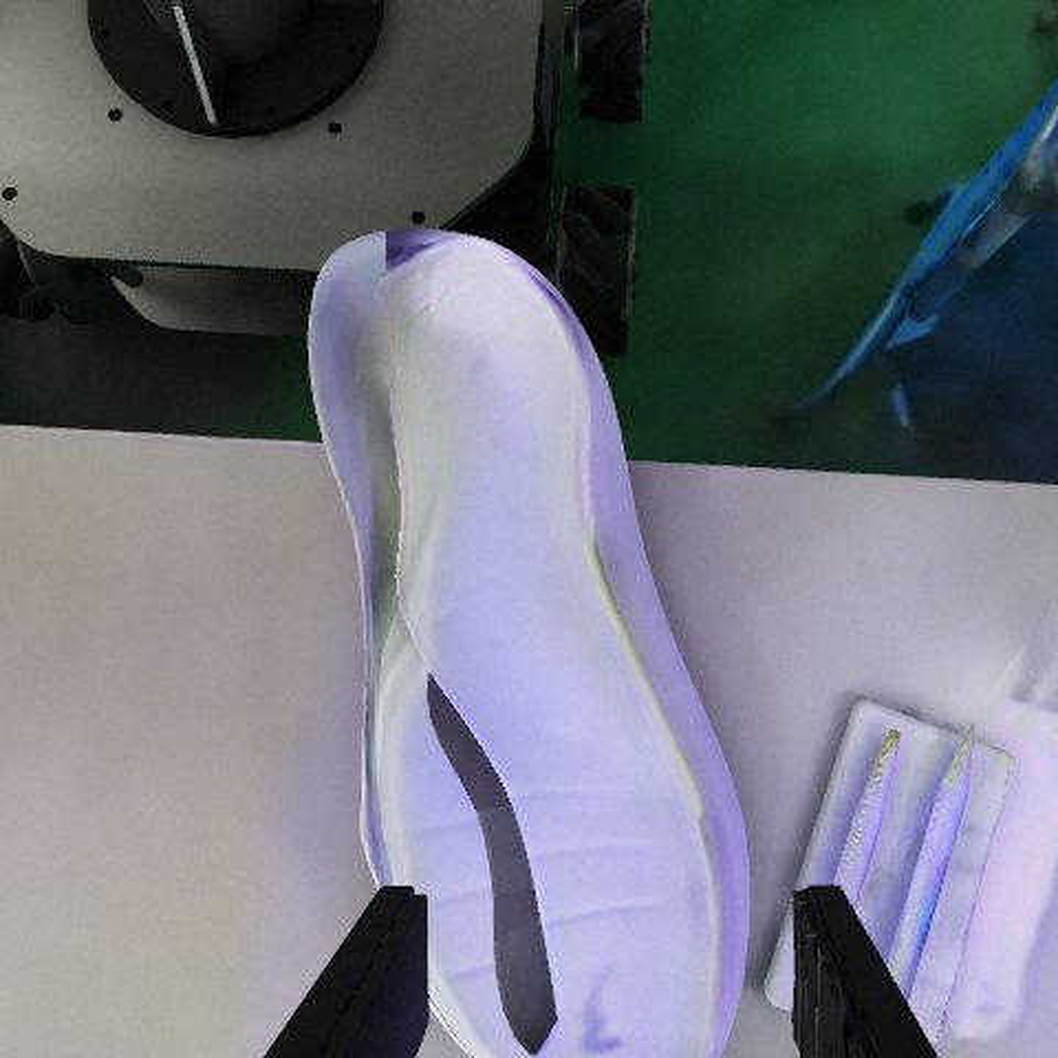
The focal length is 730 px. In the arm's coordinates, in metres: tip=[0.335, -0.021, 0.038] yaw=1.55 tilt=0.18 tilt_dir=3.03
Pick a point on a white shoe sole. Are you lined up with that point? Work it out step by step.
White shoe sole: at (516, 598)
Where the gripper would land: (614, 856)
Gap right in the picture ≈ -0.027 m
Gap up in the picture ≈ 0.072 m
Picture right, in the arm's axes = (cos(yaw), sin(yaw)) = (cos(1.55), sin(1.55)) = (0.021, 1.000)
Picture up, in the arm's axes = (-sin(yaw), cos(yaw)) = (-1.000, 0.021)
Move = gap right · picture right + gap up · picture up = -0.027 · (0.021, 1.000) + 0.072 · (-1.000, 0.021) = (-0.073, -0.025) m
Goal = tip + move = (0.335, -0.021) + (-0.073, -0.025) = (0.262, -0.046) m
Distance to move = √((-0.073)² + (-0.025)²) = 0.077 m
Lined up (within 0.02 m)? 0.077 ≥ 0.02, so no
